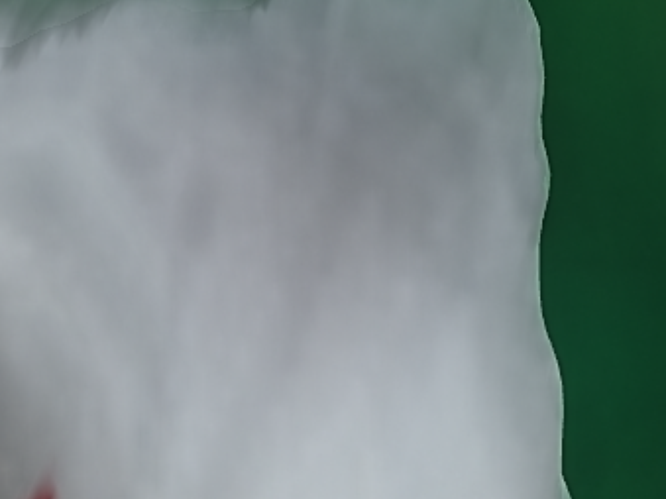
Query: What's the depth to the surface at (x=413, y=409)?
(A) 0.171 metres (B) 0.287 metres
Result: A
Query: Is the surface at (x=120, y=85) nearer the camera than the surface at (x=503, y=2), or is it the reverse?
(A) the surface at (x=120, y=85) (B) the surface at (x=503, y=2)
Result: A
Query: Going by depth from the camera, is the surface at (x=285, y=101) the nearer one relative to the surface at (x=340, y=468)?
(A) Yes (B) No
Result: B
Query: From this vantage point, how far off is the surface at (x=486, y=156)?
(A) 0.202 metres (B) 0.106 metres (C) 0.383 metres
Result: A
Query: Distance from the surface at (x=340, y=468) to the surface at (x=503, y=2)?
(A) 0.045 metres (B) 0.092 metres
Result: B
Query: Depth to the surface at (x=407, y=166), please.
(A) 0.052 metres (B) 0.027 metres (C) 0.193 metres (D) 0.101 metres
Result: C
